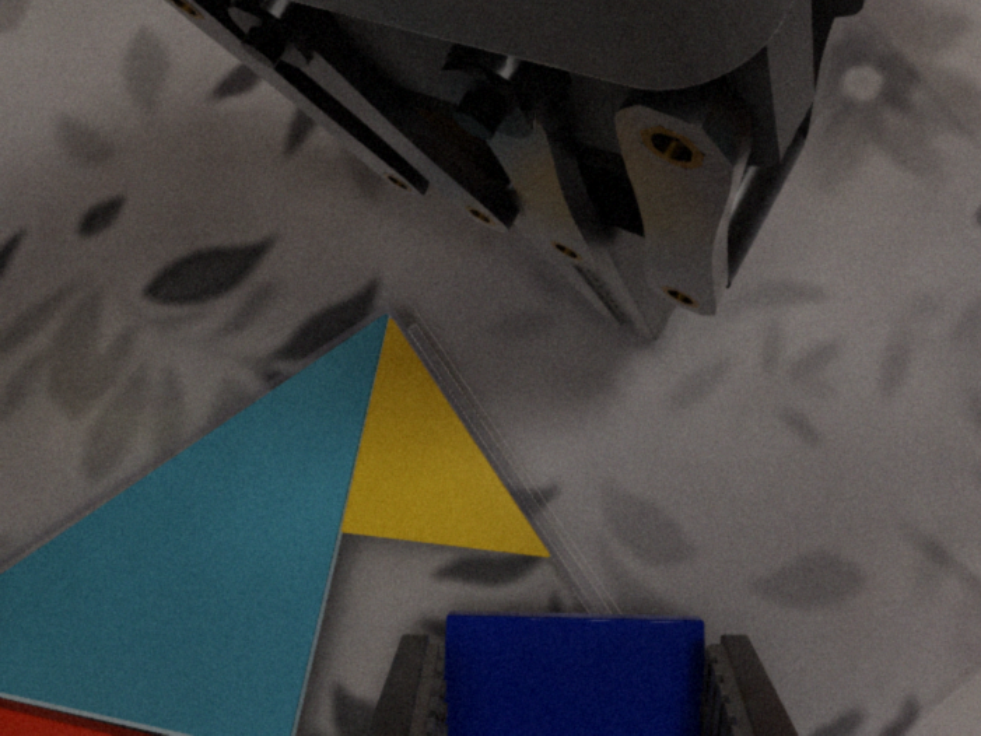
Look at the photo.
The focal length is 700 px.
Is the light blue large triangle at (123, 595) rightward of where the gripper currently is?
no
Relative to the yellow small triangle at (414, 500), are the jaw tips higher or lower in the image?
In the image, the jaw tips appear lower than the yellow small triangle at (414, 500).
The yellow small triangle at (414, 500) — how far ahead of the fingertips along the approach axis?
That'd be 3.8 cm.
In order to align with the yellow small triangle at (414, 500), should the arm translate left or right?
Should be left.
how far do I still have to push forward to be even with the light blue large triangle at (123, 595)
About 2.9 cm along the axis.
